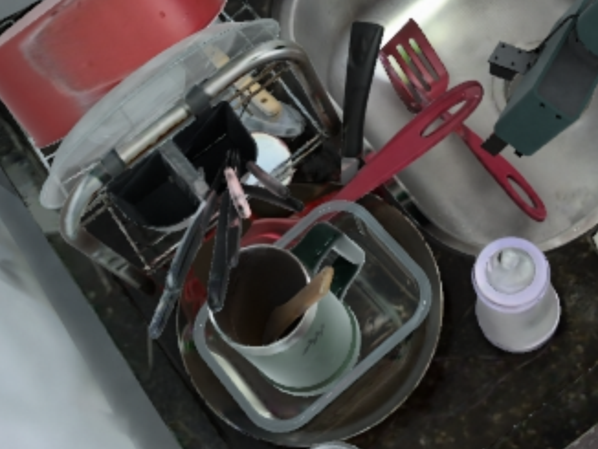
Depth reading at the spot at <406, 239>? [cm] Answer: around 97.9 centimetres
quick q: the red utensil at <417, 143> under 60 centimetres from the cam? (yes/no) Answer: no
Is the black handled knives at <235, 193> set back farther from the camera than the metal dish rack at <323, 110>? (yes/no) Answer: no
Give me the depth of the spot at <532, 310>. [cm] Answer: around 84.0 centimetres
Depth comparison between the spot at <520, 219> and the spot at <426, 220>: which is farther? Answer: the spot at <520, 219>
